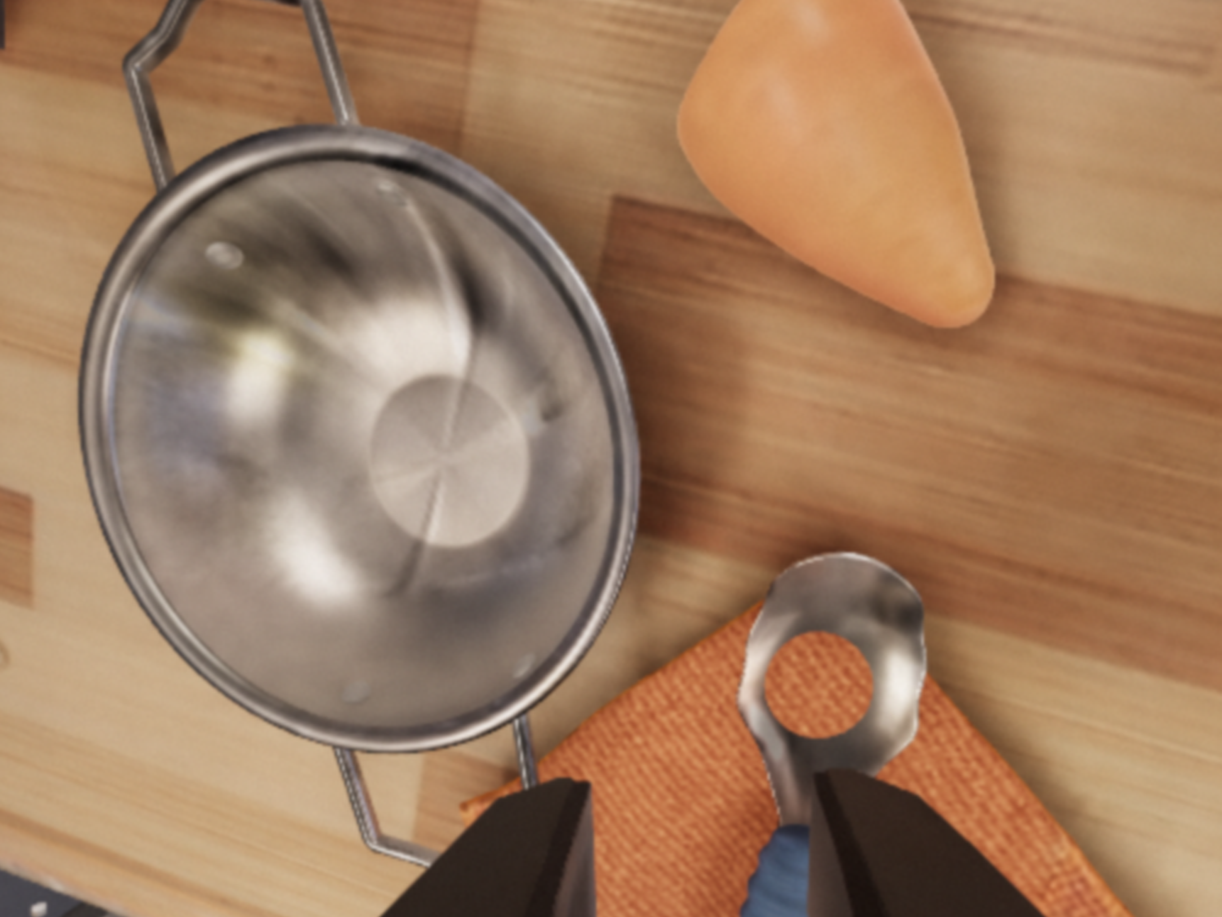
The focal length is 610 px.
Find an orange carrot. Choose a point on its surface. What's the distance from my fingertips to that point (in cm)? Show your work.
Where the fingertips would meet: pixel (704, 848), depth ≈ 8.0 cm
Orange carrot: pixel (885, 182), depth ≈ 7.9 cm
Forward = object depth - fingertip depth = 7.9 - 8.0 = -0.1 cm
Right of the fingertips ≈ 2.3 cm
Down from the fingertips ≈ -8.6 cm
Distance = √(forward² + right² + down²) = √((-0.1)² + 2.3² + (-8.6)²) = 8.9 cm
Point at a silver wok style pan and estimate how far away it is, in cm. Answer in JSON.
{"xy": [353, 465], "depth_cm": 12.6}
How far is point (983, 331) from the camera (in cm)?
10.4
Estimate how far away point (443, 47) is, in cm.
11.1
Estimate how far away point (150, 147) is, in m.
0.093
